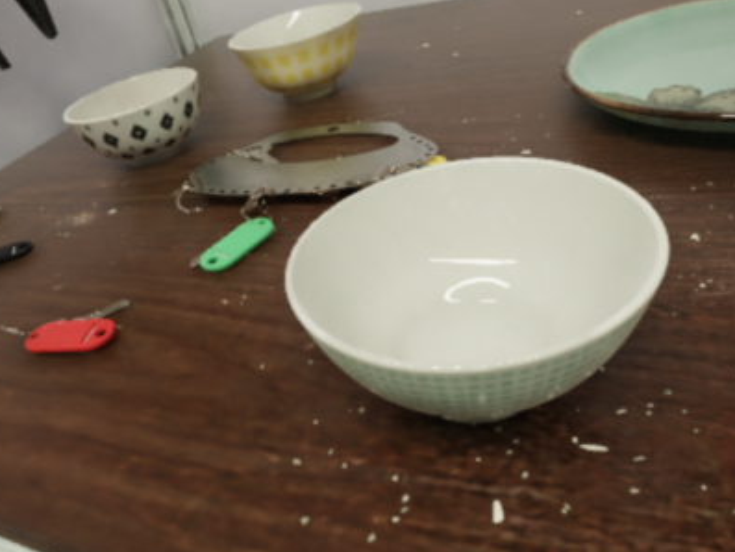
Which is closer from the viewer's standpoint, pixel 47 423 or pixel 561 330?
pixel 561 330

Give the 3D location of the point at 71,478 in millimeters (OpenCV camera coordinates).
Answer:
(-111, 76, 203)

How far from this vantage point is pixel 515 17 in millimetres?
579

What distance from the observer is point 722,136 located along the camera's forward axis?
0.316m

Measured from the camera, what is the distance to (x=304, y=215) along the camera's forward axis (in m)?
0.335

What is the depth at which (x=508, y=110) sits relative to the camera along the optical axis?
1.313 ft

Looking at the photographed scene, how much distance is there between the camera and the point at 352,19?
46.4cm

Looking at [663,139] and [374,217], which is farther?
[663,139]

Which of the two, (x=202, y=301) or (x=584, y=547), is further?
(x=202, y=301)

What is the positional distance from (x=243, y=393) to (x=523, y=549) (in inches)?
4.64

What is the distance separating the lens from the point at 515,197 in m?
0.217

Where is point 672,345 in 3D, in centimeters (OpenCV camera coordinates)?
(10.5, 2.4, 20.5)

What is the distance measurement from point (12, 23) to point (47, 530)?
0.641 m

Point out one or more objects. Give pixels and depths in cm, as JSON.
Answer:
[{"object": "grey key holder plate", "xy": [254, 186], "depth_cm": 35.9}, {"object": "white bowl", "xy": [115, 126], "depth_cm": 41.1}, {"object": "off-white bowl", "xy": [450, 258], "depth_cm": 22.7}]

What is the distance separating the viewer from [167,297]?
0.958 ft

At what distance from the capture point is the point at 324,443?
19.6 centimetres

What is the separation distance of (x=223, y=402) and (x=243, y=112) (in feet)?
1.190

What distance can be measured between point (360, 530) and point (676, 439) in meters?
0.098
